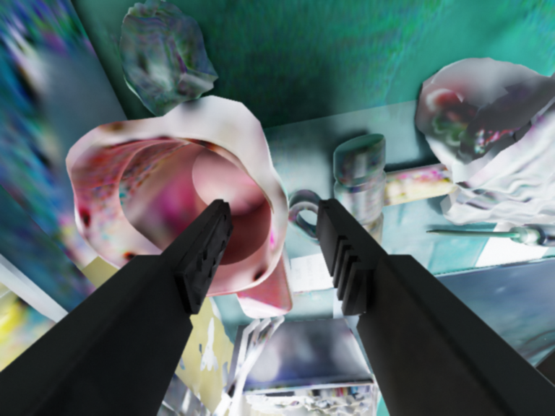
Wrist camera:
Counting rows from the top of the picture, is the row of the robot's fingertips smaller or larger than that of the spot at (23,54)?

The row number is larger for the robot's fingertips.

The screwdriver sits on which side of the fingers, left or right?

Pretty sure it's right.

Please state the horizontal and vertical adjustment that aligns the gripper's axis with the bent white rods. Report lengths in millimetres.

Go 21 mm left and 149 mm down.

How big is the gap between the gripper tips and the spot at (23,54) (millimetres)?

My estimate: 118 mm.

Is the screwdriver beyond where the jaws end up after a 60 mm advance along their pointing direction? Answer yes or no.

no

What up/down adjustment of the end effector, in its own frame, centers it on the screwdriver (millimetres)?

A correction of 41 mm down.

